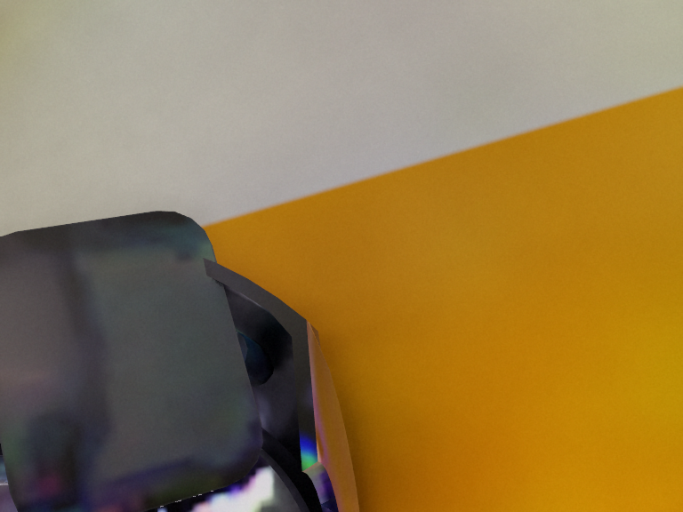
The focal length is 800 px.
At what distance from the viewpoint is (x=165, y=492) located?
9.2 centimetres

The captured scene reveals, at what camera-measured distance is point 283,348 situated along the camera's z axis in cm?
11.6

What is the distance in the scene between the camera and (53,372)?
0.304 ft

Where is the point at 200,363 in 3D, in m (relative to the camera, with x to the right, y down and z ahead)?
(-0.017, 0.013, 0.099)

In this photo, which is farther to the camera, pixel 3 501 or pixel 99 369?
pixel 3 501

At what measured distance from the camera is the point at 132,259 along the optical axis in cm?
10.1

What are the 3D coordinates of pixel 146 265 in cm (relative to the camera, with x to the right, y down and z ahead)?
(-2.5, 0.1, 10.1)

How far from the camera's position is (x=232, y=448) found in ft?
0.317

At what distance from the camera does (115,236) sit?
0.101 meters

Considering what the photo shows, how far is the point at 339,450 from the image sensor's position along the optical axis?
11.3 centimetres

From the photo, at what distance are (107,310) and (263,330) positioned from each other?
25 mm

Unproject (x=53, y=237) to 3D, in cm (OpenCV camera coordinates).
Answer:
(-3.5, -0.2, 9.8)

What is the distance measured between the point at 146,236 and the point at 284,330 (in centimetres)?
2.3

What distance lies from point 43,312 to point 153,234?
0.055 ft

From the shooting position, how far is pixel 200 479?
3.70 inches

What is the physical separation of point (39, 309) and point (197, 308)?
1.9 cm

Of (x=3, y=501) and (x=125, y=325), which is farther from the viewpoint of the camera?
(x=3, y=501)

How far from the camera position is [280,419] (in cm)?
13.0

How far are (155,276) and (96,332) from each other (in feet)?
0.033

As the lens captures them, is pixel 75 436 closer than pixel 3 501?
Yes

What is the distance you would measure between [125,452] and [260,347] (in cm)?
2.9
